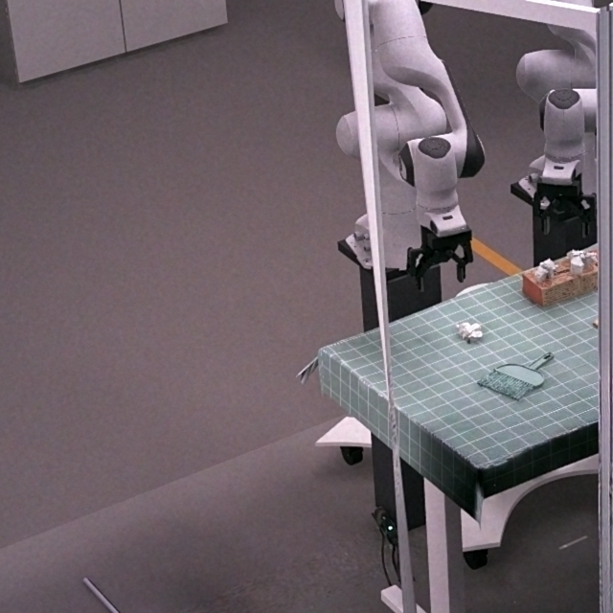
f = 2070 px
(1) Estimate the camera's range to the green brush at (507, 387). Measure in feet. Leave out the unit.
Solution: 14.3
(2) Could you estimate how far the crumpled tissue at (580, 263) is from the camera? Measure in feet. Leave out the unit.
Solution: 15.3
(3) How far back from the lens is the surface at (556, 104)? Measure in feet. Leave out the unit.
Solution: 14.6
(4) From where this photo was taken, how far away is the surface at (402, 150)? Measure in feet. Leave out the unit.
Solution: 14.5
(5) I want to know how far the green brush at (507, 387) is from the crumpled tissue at (580, 263). Measure in feet. Leave out the unit.
Solution: 1.4
